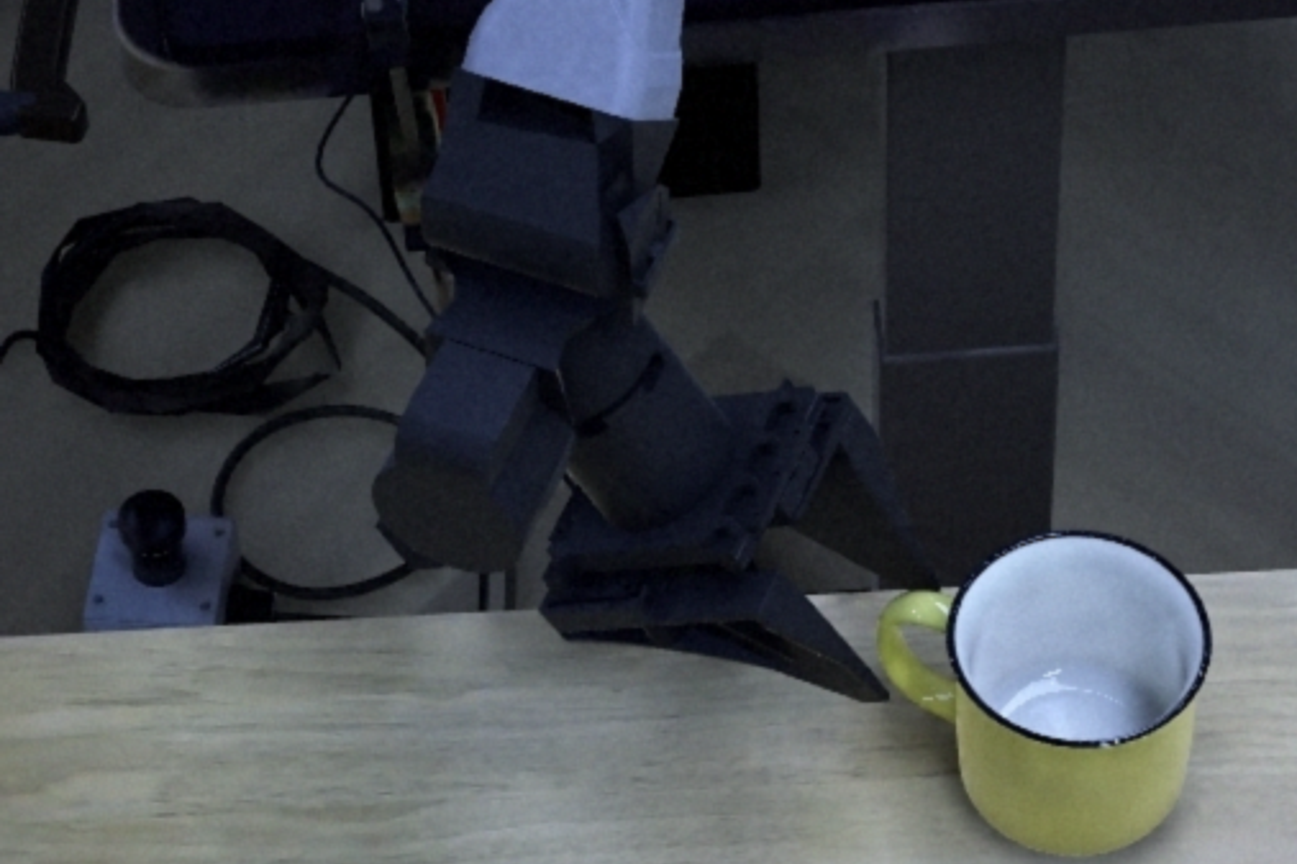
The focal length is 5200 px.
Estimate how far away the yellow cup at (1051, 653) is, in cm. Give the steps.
True size ≈ 11.8 cm
Endpoints: (999, 548), (1143, 835)
Size in the image = √((1143 - 999)² + (835 - 548)²) = 321 px
Depth = focal length × true size / size in the image = 5200 × 11.8 / 321 = 191.2 cm
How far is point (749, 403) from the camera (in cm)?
189.9
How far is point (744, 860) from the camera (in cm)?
192.3
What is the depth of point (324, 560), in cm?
287.3
